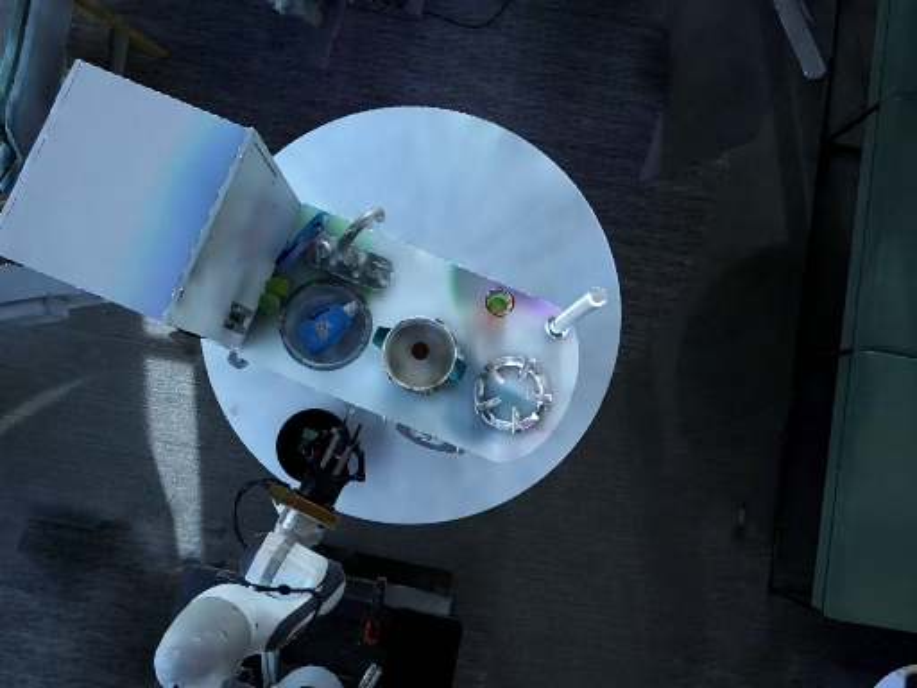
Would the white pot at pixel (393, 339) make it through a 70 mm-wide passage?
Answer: No.
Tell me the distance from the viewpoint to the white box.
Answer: 1011 mm.
